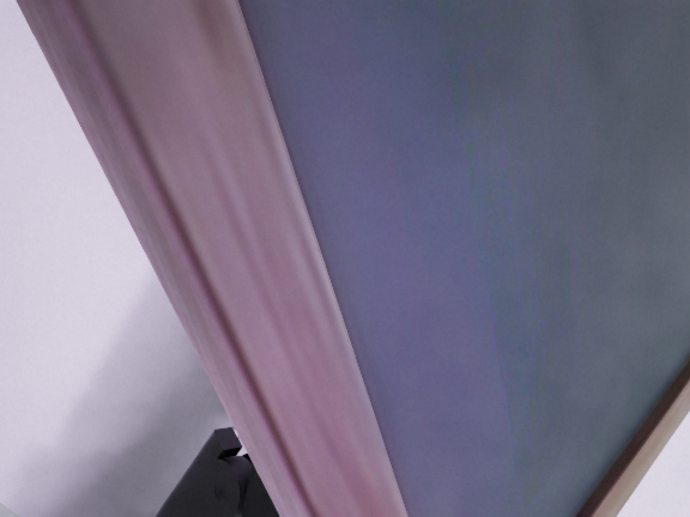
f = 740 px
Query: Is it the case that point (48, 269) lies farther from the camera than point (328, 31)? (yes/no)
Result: Yes.
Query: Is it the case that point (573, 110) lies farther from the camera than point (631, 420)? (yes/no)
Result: No.
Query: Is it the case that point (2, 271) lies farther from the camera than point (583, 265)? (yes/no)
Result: Yes.
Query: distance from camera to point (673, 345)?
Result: 30.8 centimeters.
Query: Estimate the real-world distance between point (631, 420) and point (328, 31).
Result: 23.5 centimeters.
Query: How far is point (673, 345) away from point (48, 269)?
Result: 27.3 centimeters.
